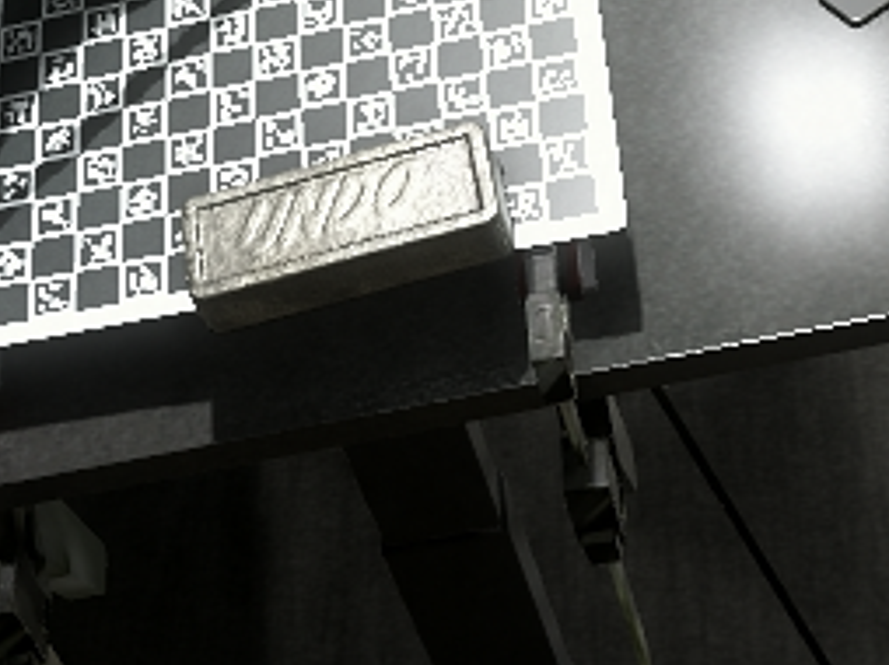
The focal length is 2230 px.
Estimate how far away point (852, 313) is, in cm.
88.2
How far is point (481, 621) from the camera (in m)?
1.33
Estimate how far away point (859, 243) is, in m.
0.90
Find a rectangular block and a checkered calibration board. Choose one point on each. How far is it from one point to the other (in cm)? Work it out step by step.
Rectangular block: at (302, 218), depth ≈ 88.1 cm
Checkered calibration board: at (442, 12), depth ≈ 95.3 cm
Difference in the image plane ≈ 10.5 cm
Depth difference = 95.3 − 88.1 = 7.2 cm
Straight-line distance = √(difference in the image plane² + depth difference²) = √(10.5² + 7.2²) = 12.7 cm
